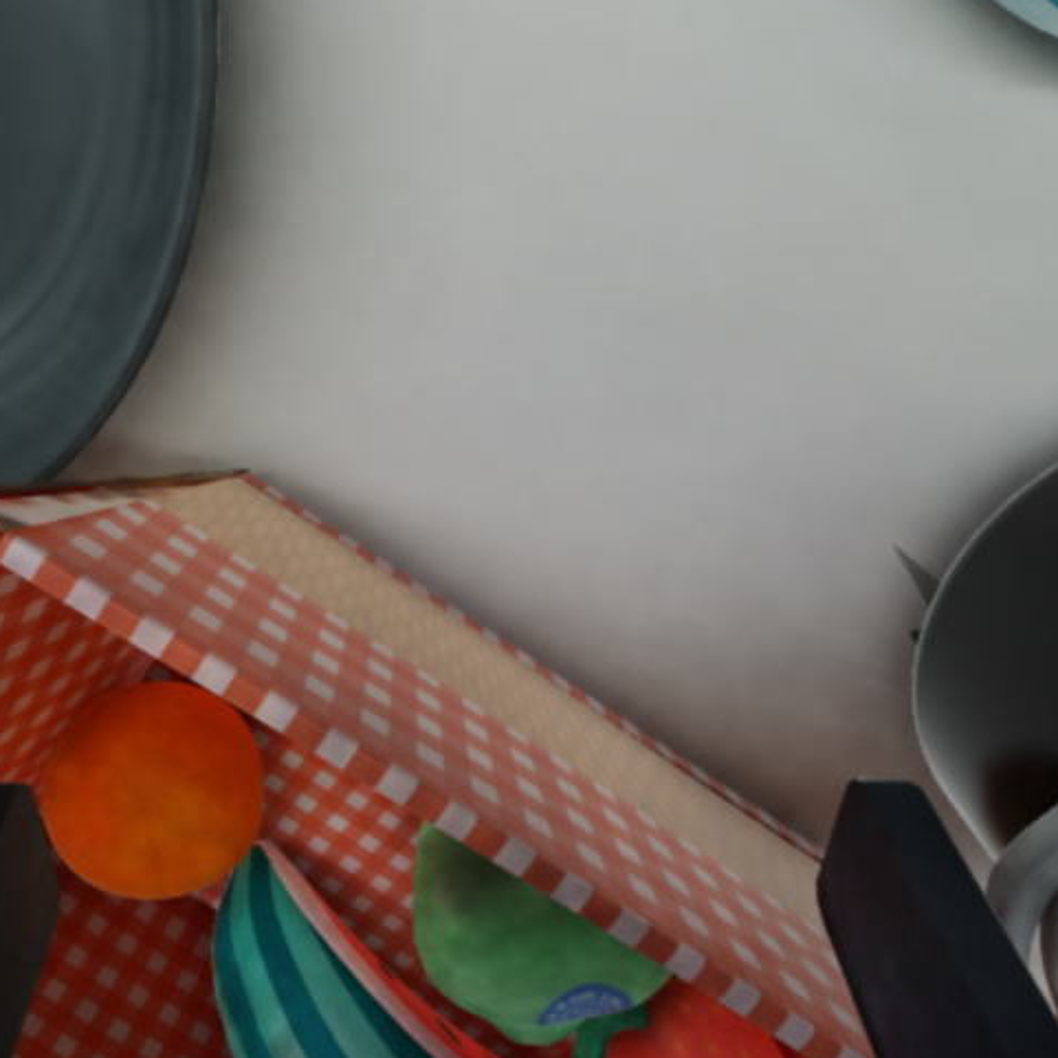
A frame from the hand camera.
the plush orange at (137,751) grip opening (cm): 5.4
